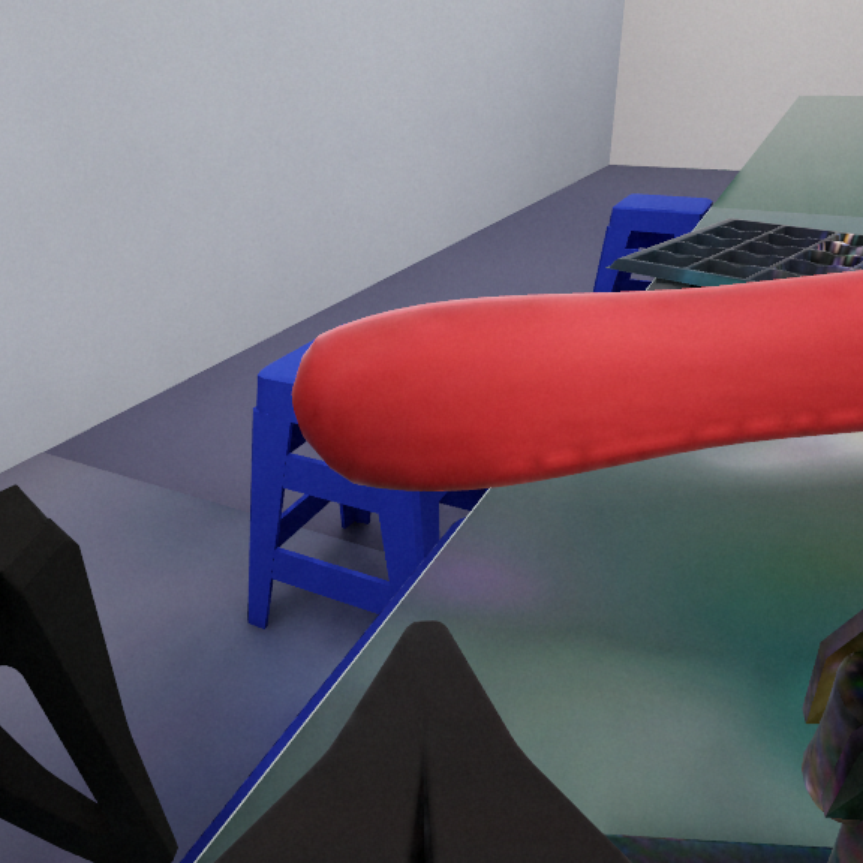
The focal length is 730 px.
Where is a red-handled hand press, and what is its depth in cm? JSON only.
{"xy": [424, 420], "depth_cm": 6.5}
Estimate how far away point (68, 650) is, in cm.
14.1
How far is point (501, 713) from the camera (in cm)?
25.7
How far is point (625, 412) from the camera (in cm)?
6.5
